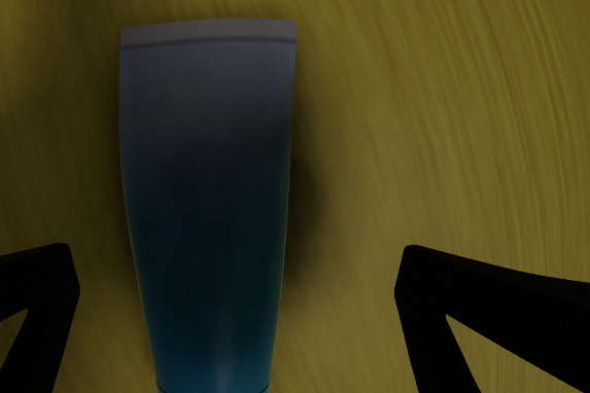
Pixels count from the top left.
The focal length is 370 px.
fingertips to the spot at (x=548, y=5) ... 16.0 centimetres
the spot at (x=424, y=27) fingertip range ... 10.0 centimetres
